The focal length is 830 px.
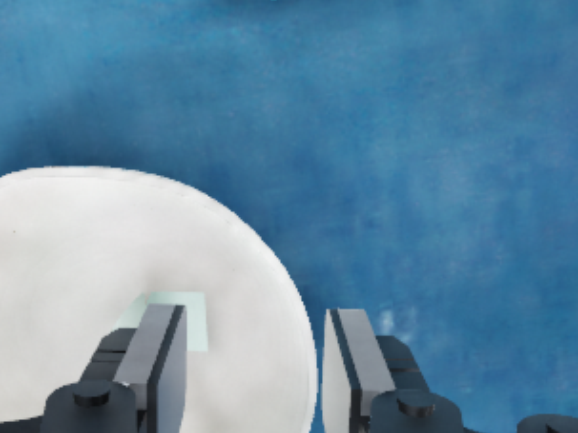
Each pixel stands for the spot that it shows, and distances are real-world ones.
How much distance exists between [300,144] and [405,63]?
1.53 inches

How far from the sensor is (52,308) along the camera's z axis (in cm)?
24.9

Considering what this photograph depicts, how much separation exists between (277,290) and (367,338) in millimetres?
80

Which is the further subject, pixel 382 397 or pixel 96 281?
pixel 96 281

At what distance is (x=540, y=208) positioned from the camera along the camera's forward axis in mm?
260

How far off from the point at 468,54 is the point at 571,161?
0.151ft

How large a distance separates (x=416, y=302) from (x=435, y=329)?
0.037 ft

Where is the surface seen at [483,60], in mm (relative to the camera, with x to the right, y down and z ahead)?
(57, -46, 248)

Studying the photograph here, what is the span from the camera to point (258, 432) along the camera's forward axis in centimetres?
23.6

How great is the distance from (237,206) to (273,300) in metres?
0.040

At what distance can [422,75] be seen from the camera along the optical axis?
0.248 m

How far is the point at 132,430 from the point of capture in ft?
0.342

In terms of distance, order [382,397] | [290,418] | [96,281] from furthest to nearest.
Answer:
[96,281] → [290,418] → [382,397]

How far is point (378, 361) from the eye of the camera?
13.1cm

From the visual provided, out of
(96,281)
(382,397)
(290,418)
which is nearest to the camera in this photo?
(382,397)

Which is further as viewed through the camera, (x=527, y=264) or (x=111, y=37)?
(x=527, y=264)

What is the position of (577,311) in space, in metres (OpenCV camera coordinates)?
(0.091, 0.030, 0.269)

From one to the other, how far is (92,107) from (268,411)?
0.102 metres

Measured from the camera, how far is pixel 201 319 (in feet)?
0.819

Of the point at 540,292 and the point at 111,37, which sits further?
the point at 540,292

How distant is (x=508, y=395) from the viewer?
0.275 meters

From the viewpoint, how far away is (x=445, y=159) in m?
0.255

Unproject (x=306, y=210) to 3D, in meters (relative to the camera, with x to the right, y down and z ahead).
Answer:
(0.005, -0.002, 0.257)
